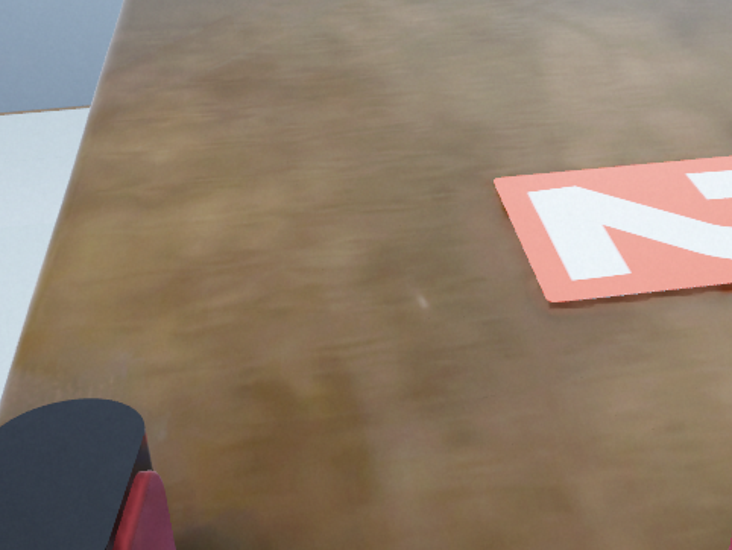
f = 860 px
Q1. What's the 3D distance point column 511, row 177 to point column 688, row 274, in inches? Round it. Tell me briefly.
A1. Approximately 3 inches.

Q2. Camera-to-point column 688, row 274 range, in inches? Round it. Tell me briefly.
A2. Around 11 inches.

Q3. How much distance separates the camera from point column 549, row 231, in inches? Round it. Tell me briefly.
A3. Close to 12 inches.

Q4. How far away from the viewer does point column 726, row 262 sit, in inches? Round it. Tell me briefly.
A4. Around 11 inches.

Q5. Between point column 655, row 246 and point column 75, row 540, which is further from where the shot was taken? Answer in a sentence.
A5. Point column 655, row 246 is the farther one.

